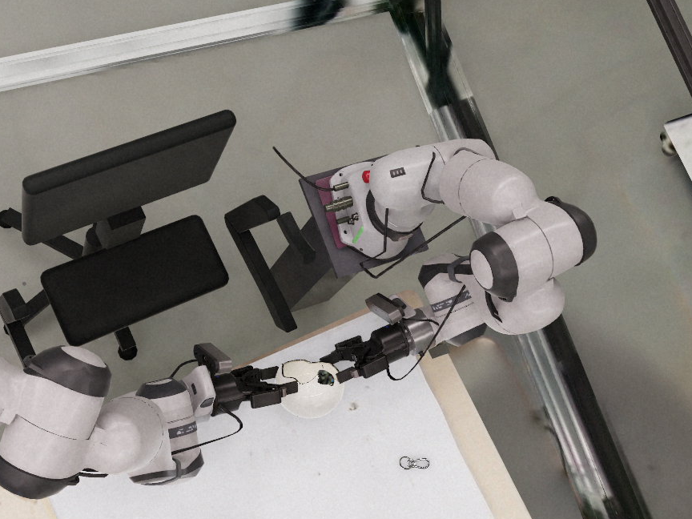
i need the depth for the white eggshell shaped bowl at pixel (327, 389)
Answer in feet.
6.6 feet.
Guess how far the spot at (79, 461) is from the lens. Answer in feet.
4.8 feet.
Depth of the spot at (436, 269) from the viewer, in feet?
6.6 feet.
depth of the spot at (315, 421)
Answer in feet.
6.9 feet.
